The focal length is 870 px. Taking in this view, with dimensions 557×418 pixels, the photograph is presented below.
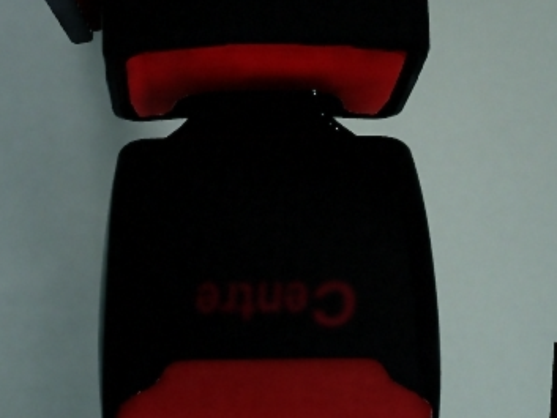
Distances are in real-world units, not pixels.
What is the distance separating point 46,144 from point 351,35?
174 millimetres

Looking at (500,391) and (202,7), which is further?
(500,391)

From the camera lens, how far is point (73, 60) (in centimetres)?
28.7

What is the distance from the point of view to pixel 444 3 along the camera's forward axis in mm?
303

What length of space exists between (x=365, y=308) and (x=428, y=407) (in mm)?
17

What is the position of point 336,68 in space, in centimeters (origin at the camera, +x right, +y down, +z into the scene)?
(0.9, -2.2, 13.6)

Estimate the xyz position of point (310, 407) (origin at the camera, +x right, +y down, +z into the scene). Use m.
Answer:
(0.004, 0.028, 0.122)

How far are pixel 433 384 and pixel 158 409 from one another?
0.039 meters

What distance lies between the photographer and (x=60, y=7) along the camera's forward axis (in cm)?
14.0

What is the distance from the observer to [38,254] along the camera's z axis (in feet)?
0.889

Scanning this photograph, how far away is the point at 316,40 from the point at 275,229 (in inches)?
1.12

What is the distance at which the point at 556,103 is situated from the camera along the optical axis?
0.299 meters

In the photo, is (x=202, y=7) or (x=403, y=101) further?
(x=403, y=101)

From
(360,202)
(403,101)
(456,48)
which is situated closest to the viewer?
(360,202)

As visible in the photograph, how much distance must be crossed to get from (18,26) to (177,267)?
19.6 cm

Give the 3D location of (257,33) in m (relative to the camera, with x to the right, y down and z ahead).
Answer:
(-0.003, -0.025, 0.127)

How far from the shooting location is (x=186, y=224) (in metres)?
0.123

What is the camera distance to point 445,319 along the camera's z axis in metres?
0.279

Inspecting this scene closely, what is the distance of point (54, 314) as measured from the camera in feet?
0.877

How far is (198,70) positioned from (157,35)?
1.1cm

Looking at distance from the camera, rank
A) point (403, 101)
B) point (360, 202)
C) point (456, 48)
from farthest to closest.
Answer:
point (456, 48)
point (403, 101)
point (360, 202)

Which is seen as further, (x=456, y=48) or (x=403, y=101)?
(x=456, y=48)

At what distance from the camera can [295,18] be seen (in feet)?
0.418
